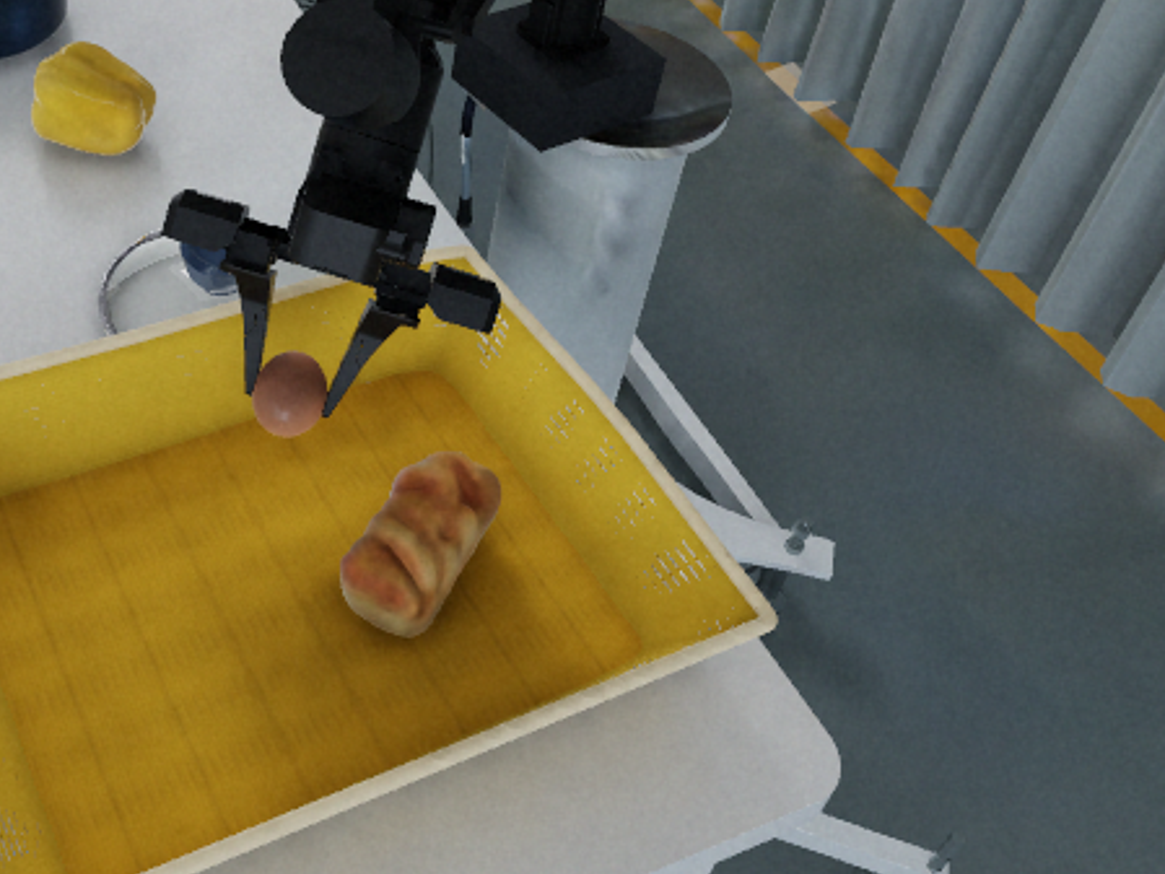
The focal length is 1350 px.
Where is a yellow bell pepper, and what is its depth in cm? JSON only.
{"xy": [107, 105], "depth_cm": 101.6}
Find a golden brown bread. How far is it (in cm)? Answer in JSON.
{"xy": [416, 553], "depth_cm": 72.6}
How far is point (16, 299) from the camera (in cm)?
92.4
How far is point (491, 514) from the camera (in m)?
0.766
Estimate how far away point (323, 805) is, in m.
0.596
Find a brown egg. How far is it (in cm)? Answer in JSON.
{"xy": [291, 400], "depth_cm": 73.7}
